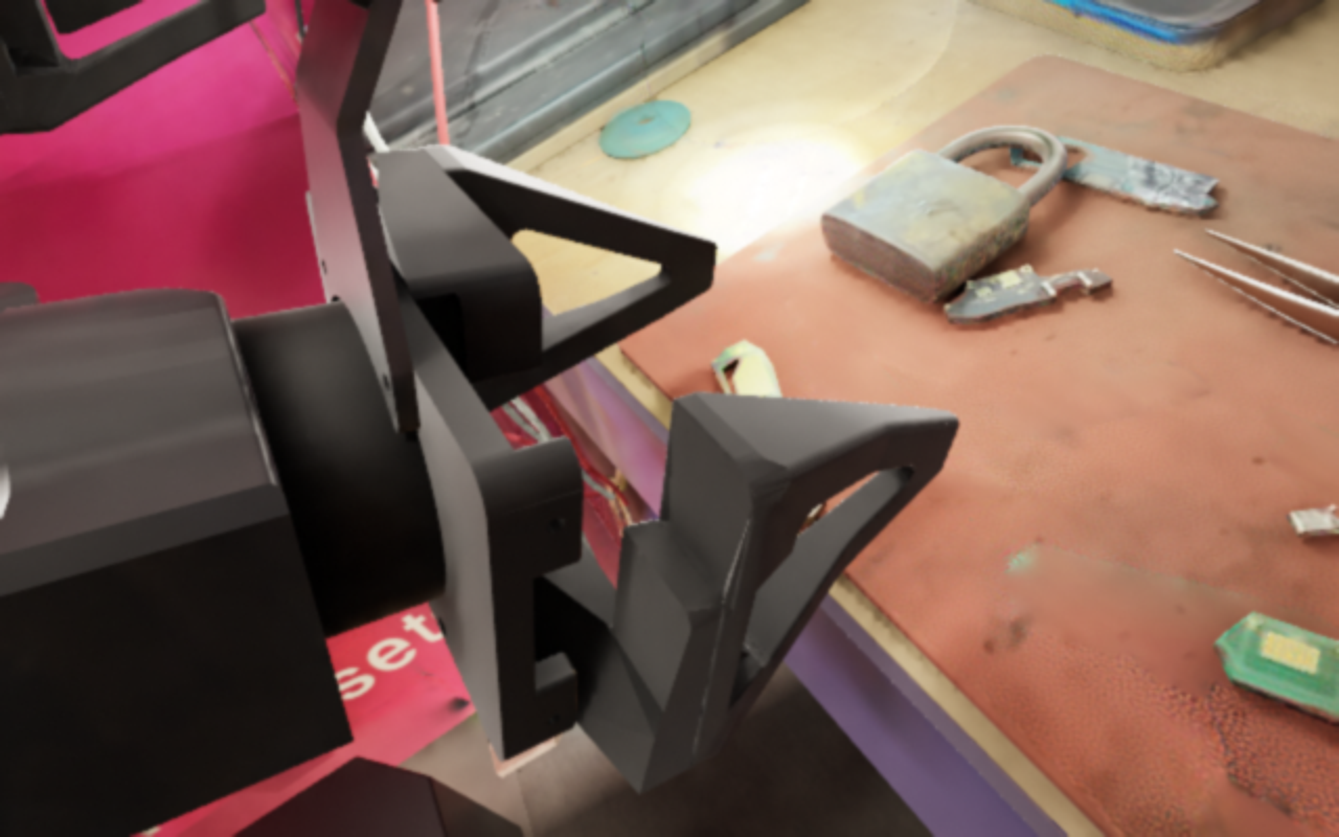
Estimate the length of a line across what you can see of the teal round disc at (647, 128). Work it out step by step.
Real size ≈ 4.2 cm
Edges: (602, 151), (688, 108)
Size in pixels = √((688 − 602)² + (151 − 108)²) = 96 px
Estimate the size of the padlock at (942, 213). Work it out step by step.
Real size ≈ 7.2 cm
Edges: (862, 269), (1054, 136)
Size in pixels = √((1054 − 862)² + (269 − 136)²) = 234 px
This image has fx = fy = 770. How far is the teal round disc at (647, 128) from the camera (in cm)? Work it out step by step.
Depth = focal length × real size ÷ size in pixels = 770 × 4.2 ÷ 96 = 33.7 cm
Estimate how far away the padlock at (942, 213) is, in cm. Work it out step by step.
Depth = focal length × real size ÷ size in pixels = 770 × 7.2 ÷ 234 = 23.7 cm
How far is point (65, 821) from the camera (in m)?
0.102
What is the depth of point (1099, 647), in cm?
15.5
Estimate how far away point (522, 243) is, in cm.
30.9
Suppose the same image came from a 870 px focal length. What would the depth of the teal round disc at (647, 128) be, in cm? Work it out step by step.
Depth = focal length × real size ÷ size in pixels = 870 × 4.2 ÷ 96 = 38.1 cm
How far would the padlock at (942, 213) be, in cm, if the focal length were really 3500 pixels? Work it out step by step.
Depth = focal length × real size ÷ size in pixels = 3500 × 7.2 ÷ 234 = 107.7 cm
